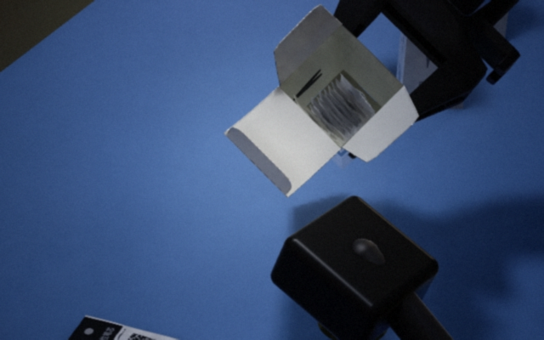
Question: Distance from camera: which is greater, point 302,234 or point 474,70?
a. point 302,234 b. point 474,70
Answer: b. point 474,70

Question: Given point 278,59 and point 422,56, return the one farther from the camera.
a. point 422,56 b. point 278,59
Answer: a. point 422,56

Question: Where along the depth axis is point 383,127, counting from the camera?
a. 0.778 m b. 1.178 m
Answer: a. 0.778 m

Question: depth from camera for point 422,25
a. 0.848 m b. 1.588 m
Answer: a. 0.848 m

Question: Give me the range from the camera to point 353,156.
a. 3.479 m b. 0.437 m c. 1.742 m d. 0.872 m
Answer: d. 0.872 m

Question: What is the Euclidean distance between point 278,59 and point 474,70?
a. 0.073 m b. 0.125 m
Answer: b. 0.125 m

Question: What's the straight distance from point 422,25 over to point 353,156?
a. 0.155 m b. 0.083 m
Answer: b. 0.083 m

